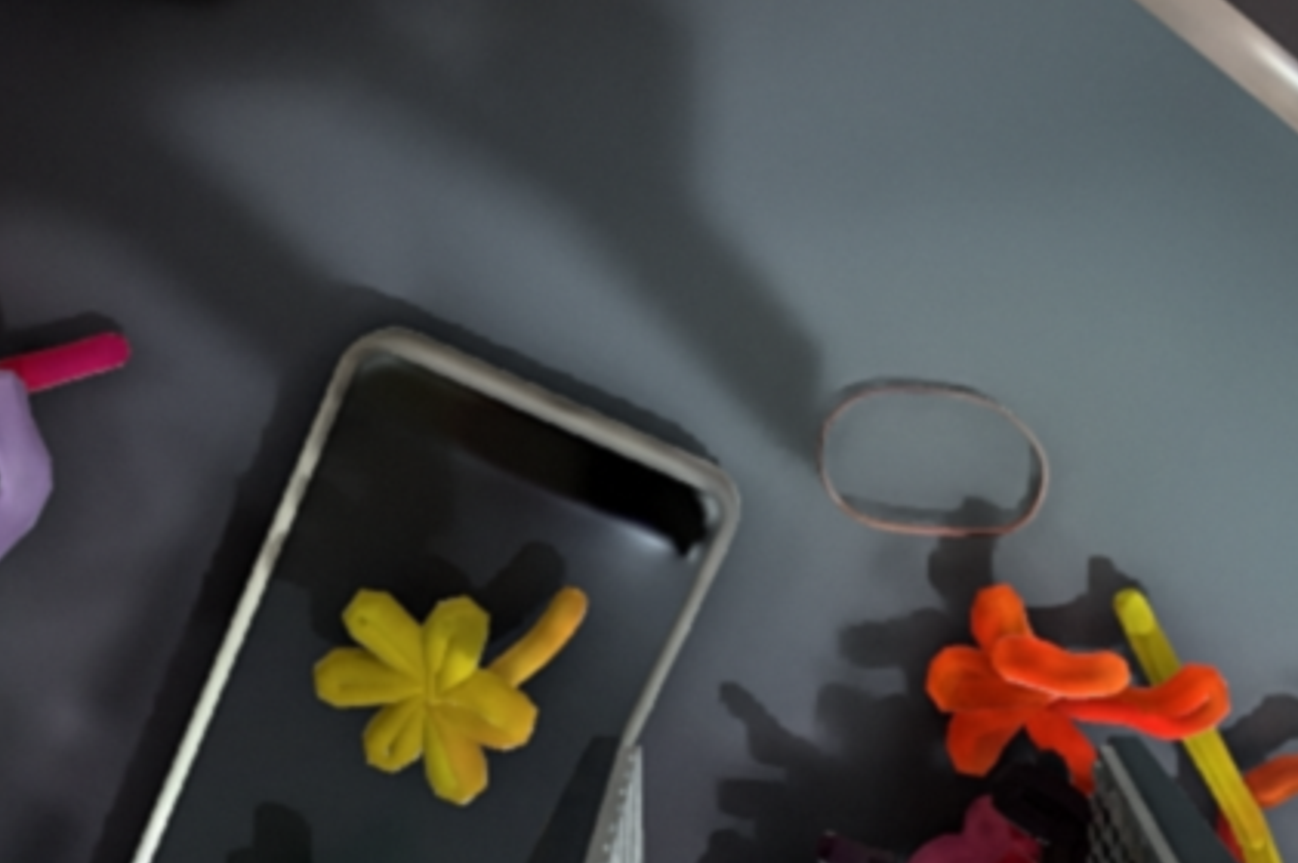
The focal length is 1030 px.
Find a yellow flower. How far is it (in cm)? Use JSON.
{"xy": [491, 707], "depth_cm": 18.1}
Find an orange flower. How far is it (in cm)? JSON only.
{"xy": [1092, 688], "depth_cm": 19.1}
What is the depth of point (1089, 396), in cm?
21.1
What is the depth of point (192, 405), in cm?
20.6
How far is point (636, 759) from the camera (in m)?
0.155
